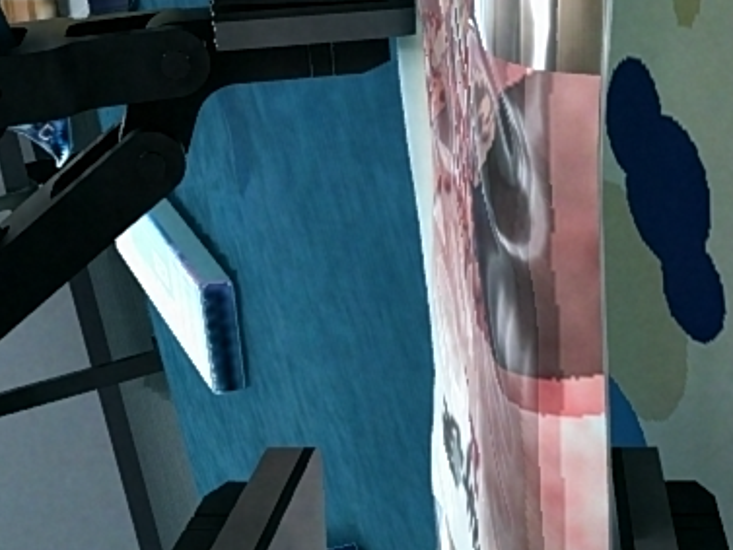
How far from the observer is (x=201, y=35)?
27.2 centimetres

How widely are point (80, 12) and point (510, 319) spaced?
1.703ft

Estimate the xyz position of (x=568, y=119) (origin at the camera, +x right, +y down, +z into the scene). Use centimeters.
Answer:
(2.1, -1.6, 15.2)

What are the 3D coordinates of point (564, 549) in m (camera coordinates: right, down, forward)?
(0.024, 0.033, 0.177)

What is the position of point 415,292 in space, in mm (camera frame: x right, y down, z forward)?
(14, 5, 426)

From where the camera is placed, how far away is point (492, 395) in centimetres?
18.5

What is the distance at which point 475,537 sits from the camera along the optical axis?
0.809ft

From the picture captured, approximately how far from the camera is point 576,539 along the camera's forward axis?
17.6 cm

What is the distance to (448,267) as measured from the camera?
254 millimetres

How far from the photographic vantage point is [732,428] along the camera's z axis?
0.198 metres

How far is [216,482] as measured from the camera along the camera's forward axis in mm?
754

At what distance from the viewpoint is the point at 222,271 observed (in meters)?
0.622

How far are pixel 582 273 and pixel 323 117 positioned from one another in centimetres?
30.7

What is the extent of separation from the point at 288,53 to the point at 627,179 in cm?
8.8

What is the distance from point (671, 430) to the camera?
0.693ft

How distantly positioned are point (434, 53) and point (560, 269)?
90 mm
